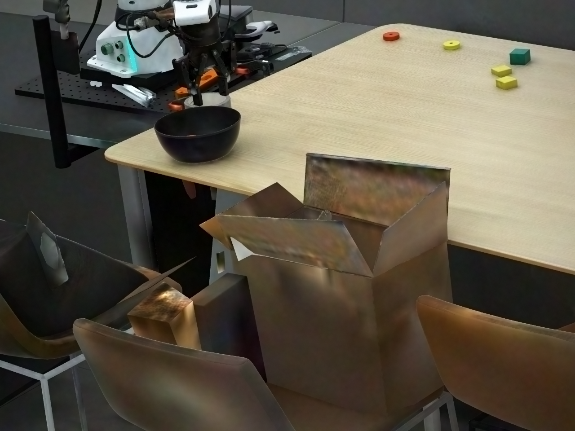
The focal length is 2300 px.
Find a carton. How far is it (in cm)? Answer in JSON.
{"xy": [351, 366], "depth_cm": 393.0}
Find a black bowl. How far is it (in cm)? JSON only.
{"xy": [210, 120], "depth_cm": 456.1}
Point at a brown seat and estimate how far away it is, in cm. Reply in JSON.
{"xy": [15, 343], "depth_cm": 427.7}
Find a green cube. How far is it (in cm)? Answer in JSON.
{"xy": [518, 55], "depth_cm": 476.9}
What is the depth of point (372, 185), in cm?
407.5
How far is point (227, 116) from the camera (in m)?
4.539
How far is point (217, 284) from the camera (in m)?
4.007
